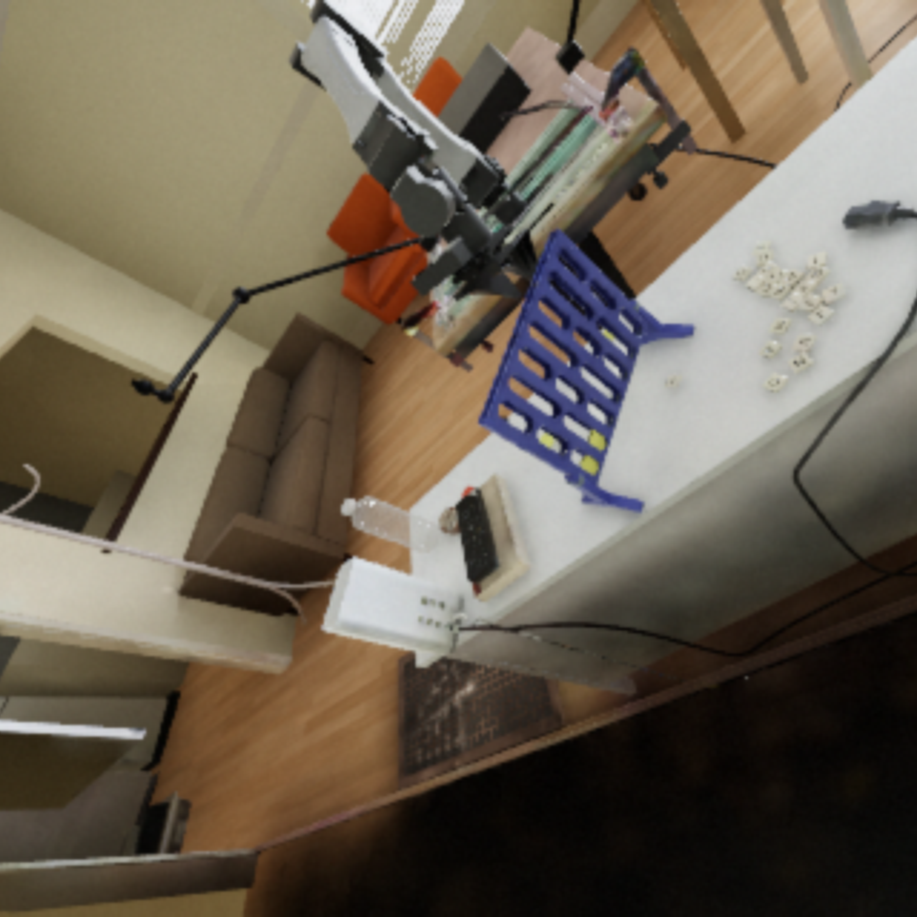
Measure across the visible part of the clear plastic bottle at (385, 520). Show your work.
Actual span: about 17.3 cm
Edge pixels: (355, 509), (438, 540)
Span in pixels = sqrt((438 - 355)^2 + (540 - 509)^2) = 89 px
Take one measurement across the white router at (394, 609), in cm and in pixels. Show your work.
Actual span: about 10.4 cm
Edge pixels: (387, 644), (403, 573)
Span in pixels = sqrt((403 - 387)^2 + (644 - 573)^2) = 73 px
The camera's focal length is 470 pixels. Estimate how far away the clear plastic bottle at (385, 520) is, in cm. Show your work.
Distance = focal length * actual span / span in pixels = 470 * 17.3 / 89 = 91.4 cm
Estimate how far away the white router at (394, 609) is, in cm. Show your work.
Distance = focal length * actual span / span in pixels = 470 * 10.4 / 73 = 67.0 cm
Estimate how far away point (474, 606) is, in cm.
77.1
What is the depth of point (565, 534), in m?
0.684
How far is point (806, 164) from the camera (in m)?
0.630
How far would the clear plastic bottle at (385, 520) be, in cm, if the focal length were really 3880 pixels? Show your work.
Distance = focal length * actual span / span in pixels = 3880 * 17.3 / 89 = 754.2 cm
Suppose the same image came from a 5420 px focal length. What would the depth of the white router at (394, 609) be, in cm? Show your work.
Distance = focal length * actual span / span in pixels = 5420 * 10.4 / 73 = 772.2 cm
